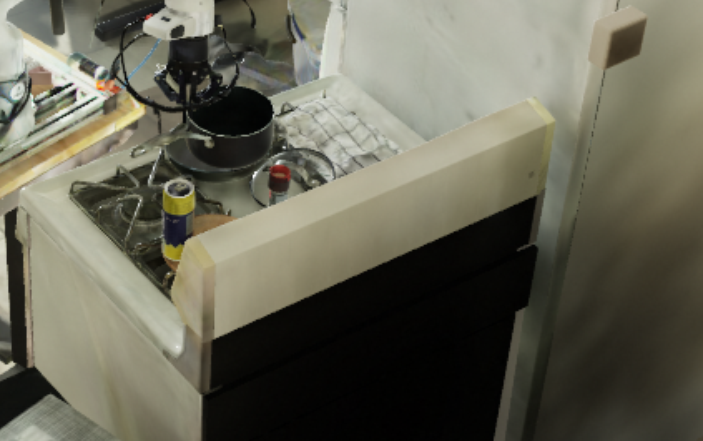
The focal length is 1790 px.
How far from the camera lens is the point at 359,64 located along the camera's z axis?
12.167 feet

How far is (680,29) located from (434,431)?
2.970 ft

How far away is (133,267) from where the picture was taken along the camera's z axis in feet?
10.516

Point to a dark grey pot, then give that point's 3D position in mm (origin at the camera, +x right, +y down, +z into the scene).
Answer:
(220, 135), at (-239, -154, 3246)

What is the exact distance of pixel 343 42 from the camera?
3.751 metres

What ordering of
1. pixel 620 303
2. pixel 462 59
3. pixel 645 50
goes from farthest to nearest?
pixel 620 303
pixel 462 59
pixel 645 50

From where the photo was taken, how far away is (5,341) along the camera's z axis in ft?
13.639

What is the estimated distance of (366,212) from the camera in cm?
300.6

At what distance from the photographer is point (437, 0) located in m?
3.419

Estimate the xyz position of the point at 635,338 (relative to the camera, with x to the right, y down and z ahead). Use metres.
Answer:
(0.596, 0.248, 3.776)

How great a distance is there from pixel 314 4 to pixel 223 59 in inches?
12.59

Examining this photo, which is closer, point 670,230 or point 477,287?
point 477,287

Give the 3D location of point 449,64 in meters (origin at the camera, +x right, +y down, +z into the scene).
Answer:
(0.189, -0.302, 3.458)

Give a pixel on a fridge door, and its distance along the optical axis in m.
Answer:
(336, 32), 3.746 m

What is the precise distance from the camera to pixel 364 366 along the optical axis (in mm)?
3225

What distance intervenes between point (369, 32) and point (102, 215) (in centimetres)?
69.5

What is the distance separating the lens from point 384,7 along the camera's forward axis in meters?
3.568

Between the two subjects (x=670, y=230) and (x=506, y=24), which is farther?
(x=670, y=230)

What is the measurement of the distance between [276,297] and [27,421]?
1.685 ft
